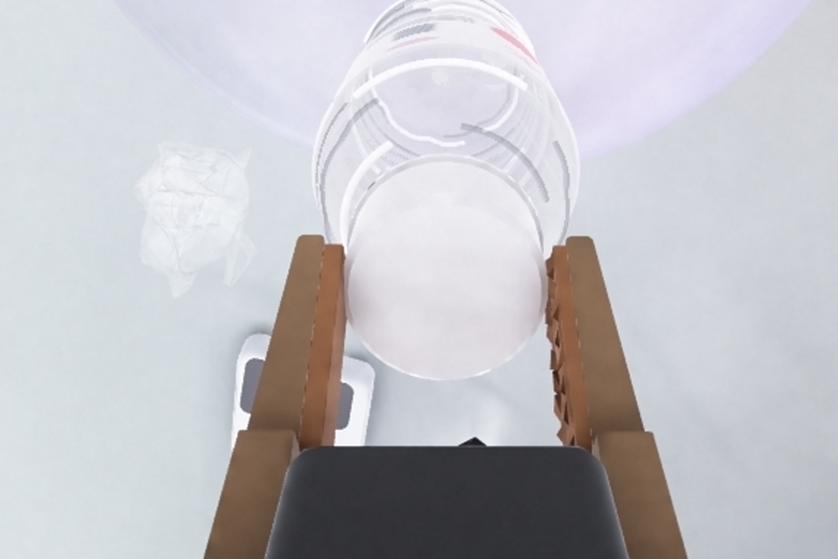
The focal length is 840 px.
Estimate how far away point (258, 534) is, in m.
0.10
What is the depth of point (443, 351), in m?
0.14
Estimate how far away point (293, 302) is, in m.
0.12
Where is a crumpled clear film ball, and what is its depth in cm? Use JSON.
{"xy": [191, 185], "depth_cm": 40.6}
